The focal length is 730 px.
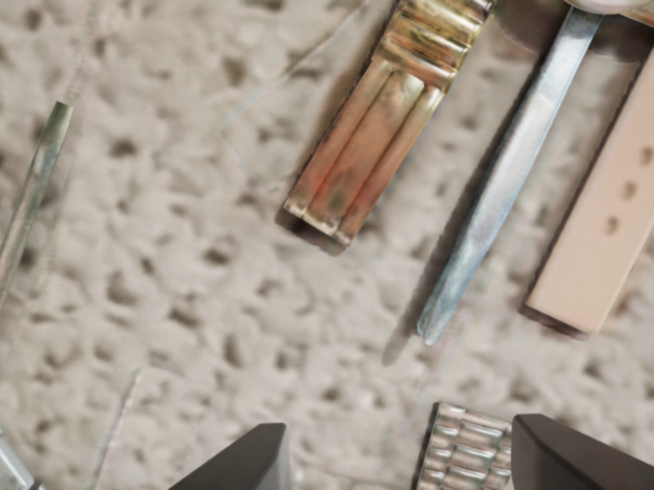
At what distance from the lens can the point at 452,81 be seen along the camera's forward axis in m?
0.147

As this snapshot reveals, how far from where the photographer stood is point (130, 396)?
0.162 metres

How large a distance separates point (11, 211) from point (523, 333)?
0.112 meters

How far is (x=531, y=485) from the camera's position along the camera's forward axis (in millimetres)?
95

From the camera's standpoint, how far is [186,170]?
15.6cm

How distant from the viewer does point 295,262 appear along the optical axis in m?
0.157

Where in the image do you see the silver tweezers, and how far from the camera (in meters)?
(559, 73), 0.146 meters

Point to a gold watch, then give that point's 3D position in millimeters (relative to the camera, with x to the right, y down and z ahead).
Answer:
(364, 133), at (8, -23, 148)

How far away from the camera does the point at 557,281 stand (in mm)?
152

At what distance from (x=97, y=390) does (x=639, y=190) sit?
4.85 inches

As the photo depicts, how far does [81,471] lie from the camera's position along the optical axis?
0.538 feet

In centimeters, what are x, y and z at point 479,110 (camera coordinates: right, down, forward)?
(3.2, -2.8, 15.2)

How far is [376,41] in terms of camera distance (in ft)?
0.497

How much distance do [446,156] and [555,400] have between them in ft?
0.192

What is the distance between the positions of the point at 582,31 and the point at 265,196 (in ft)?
0.240

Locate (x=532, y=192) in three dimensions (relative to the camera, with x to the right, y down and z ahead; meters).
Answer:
(0.044, -0.011, 0.154)
